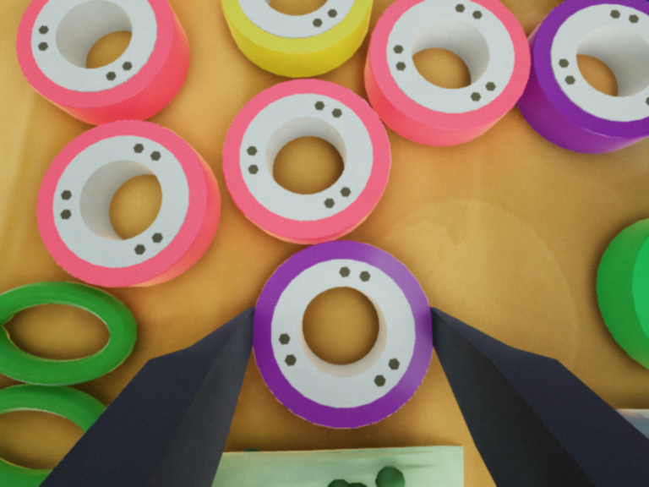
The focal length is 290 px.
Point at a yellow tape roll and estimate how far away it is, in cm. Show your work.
Pixel: (343, 24)
Edge pixels: (234, 38), (363, 38)
Apparent span = 363 - 234 = 129 px
Physical span ≈ 4.5 cm
Distance = focal length · physical span / apparent span = 290 · 4.5 / 129 = 10.1 cm
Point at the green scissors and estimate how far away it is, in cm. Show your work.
Pixel: (42, 393)
Edge pixels: (68, 281), (68, 418)
Apparent span = 418 - 281 = 137 px
Physical span ≈ 3.9 cm
Distance = focal length · physical span / apparent span = 290 · 3.9 / 137 = 8.3 cm
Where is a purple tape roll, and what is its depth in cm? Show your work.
Pixel: (382, 383)
Edge pixels: (343, 240), (343, 428)
Apparent span = 428 - 240 = 188 px
Physical span ≈ 5.2 cm
Distance = focal length · physical span / apparent span = 290 · 5.2 / 188 = 8.0 cm
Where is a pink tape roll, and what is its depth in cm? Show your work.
Pixel: (326, 209)
Edge pixels: (240, 110), (373, 209)
Apparent span = √((373 - 240)² + (209 - 110)²) = 166 px
Physical span ≈ 5.2 cm
Distance = focal length · physical span / apparent span = 290 · 5.2 / 166 = 9.1 cm
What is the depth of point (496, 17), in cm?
9.5
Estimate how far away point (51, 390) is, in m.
0.09
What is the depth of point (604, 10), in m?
0.10
